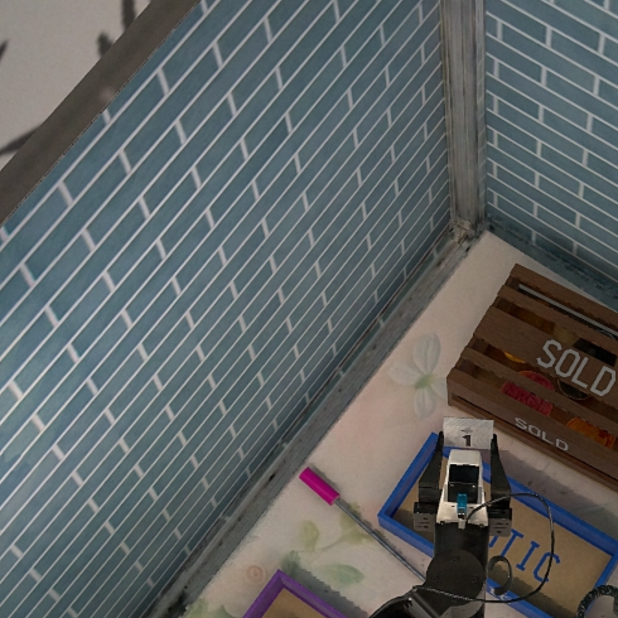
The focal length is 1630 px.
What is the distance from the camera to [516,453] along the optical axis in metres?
2.04

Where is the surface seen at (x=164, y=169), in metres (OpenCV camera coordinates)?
(-0.124, -0.120, 1.399)

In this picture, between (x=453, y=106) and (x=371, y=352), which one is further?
(x=371, y=352)

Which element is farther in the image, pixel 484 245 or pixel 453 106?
pixel 484 245

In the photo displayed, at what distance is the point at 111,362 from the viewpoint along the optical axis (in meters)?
1.53

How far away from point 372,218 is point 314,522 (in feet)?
1.28

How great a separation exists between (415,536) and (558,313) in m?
0.32

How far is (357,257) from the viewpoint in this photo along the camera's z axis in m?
1.96

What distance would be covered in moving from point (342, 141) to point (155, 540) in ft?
1.75

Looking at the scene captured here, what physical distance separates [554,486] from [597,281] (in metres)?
0.29

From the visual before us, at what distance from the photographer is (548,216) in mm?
2084

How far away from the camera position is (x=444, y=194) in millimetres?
2127

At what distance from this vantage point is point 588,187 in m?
1.94

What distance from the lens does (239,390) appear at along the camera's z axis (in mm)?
1866

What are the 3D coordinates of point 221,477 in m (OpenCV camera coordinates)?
(-0.107, 0.205, 1.989)

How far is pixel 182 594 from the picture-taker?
80.95 inches

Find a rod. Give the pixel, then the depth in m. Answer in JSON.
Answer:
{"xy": [326, 491], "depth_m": 2.021}

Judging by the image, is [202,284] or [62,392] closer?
[62,392]
